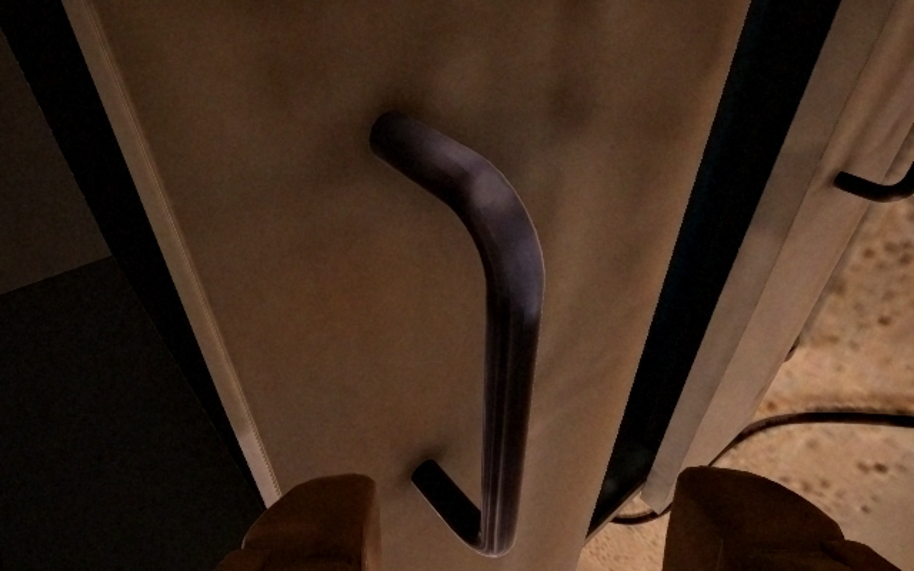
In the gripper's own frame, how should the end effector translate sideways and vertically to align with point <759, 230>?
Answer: Move 13.8 cm to the right and 1.1 cm down.
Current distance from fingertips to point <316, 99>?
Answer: Estimated at 6.4 cm.
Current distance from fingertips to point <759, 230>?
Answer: Estimated at 24.3 cm.
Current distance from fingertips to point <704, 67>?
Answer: Estimated at 11.4 cm.
